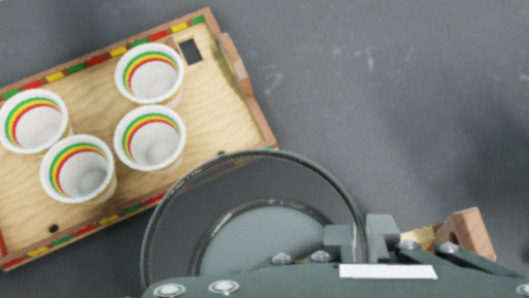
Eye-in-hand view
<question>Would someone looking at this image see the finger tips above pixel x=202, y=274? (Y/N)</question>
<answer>Y</answer>
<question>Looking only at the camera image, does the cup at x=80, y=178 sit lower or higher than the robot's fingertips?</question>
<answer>higher</answer>
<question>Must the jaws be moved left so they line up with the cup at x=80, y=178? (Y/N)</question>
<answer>Y</answer>
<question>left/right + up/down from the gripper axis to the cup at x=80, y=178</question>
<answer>15.3 cm left and 1.6 cm down</answer>
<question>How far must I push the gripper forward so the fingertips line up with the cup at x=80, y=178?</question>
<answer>roughly 15.4 cm</answer>
